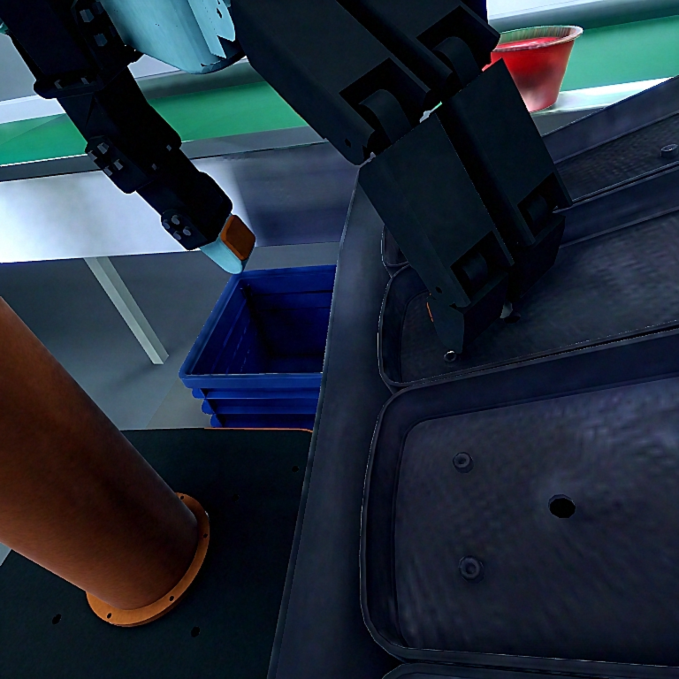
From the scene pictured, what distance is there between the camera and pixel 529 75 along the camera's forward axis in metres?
0.292

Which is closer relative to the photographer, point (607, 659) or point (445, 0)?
point (607, 659)

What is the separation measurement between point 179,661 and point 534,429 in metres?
0.623

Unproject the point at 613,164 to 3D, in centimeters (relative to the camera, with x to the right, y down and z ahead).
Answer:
(12.7, -8.1, 19.1)

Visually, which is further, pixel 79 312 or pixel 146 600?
pixel 79 312

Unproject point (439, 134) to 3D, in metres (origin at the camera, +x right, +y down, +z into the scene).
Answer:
(0.025, -0.051, 0.103)

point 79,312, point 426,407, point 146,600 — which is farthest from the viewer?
point 79,312

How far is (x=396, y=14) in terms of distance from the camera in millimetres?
103

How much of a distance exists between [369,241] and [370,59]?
158 millimetres

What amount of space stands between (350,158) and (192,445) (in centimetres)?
77.7

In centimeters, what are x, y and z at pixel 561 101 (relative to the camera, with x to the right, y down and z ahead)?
(17.5, -18.7, 32.3)

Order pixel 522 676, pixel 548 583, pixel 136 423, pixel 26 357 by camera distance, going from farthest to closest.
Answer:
pixel 136 423 > pixel 26 357 > pixel 548 583 > pixel 522 676

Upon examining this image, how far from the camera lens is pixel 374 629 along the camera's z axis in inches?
3.59

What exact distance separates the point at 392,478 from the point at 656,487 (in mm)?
68

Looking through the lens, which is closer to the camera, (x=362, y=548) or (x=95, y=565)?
(x=362, y=548)

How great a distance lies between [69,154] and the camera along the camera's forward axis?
604mm

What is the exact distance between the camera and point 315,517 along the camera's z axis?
0.436 ft

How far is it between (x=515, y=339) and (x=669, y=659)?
94 mm

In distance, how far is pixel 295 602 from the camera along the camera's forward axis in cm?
11.6

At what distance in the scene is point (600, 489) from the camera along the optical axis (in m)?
0.104

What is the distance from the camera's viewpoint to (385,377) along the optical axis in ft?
0.478

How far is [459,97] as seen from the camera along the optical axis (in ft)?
0.342

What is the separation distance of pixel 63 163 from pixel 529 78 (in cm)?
44.9
